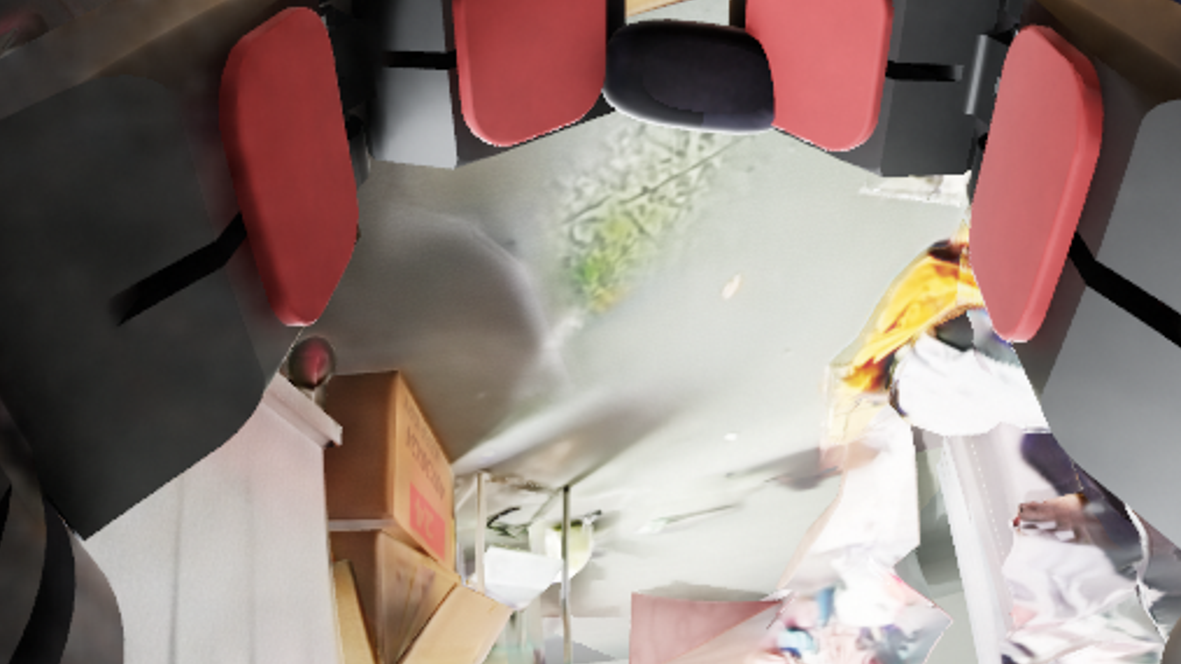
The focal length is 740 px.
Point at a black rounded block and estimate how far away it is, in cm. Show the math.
Pixel: (730, 89)
Edges: (605, 66), (773, 83)
Size in pixels = sqrt((773 - 605)^2 + (83 - 66)^2) = 169 px
Physical size ≈ 3.0 cm
Depth = focal length * physical size / size in pixels = 740 * 3.0 / 169 = 13.1 cm
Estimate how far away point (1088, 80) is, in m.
0.062
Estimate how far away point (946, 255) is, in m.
1.033
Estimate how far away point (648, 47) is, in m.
0.124
